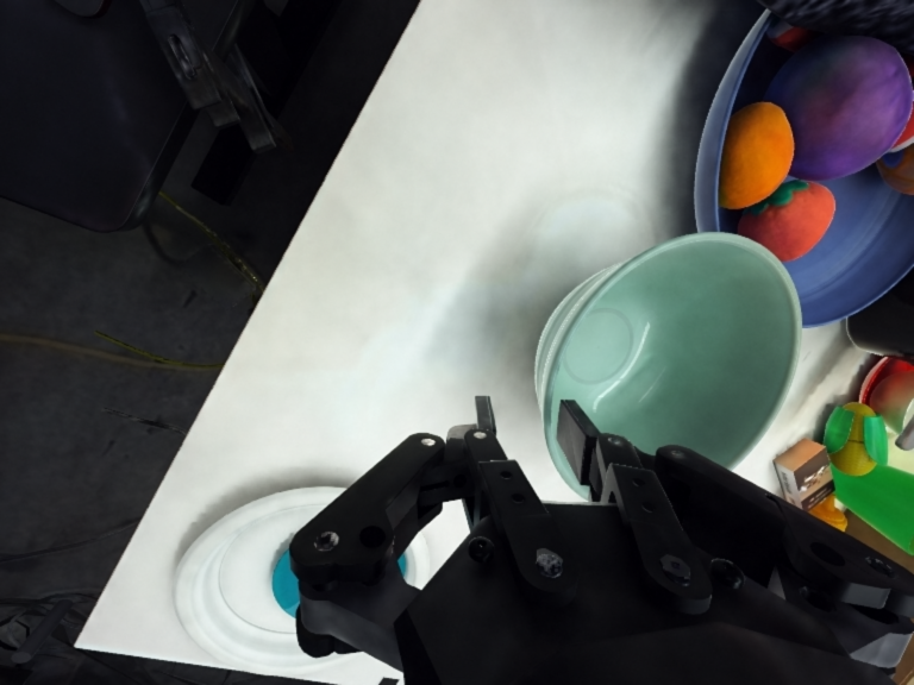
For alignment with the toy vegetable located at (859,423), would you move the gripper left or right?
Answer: right
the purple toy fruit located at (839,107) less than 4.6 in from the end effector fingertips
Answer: no
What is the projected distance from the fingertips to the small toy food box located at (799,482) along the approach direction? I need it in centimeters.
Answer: around 17.0 cm
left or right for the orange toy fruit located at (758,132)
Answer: right
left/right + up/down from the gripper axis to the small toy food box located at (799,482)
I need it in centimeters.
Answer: right: 32.2 cm, down: 15.8 cm
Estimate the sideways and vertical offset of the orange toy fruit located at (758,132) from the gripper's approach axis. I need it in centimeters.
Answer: right: 14.2 cm, up: 14.4 cm
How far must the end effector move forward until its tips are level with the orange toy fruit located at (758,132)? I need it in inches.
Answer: around 3.0 in
